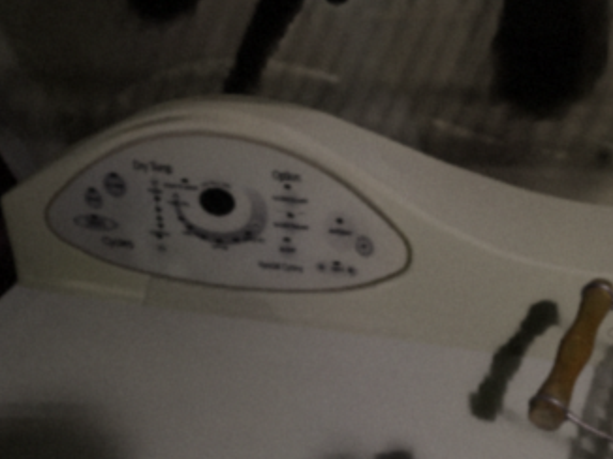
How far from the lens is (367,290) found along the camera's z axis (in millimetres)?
519

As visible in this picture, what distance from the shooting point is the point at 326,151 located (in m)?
0.518

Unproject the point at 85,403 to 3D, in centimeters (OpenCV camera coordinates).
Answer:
(-17.1, 14.8, 53.7)

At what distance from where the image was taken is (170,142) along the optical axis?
57.7 cm

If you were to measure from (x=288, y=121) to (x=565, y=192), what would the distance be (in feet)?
1.396

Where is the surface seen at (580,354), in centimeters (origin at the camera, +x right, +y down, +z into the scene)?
(15.4, 7.0, 29.6)

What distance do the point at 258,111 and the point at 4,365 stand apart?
0.316m

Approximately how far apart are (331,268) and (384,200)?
0.079 metres

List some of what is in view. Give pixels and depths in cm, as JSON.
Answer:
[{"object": "brown basket", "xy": [580, 341], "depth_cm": 30.0}]

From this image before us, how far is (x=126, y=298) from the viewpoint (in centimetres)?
63.2

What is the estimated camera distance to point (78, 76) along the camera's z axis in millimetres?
950

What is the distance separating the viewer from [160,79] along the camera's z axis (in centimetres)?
90.2

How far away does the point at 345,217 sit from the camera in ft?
1.691

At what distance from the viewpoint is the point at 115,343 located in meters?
0.590
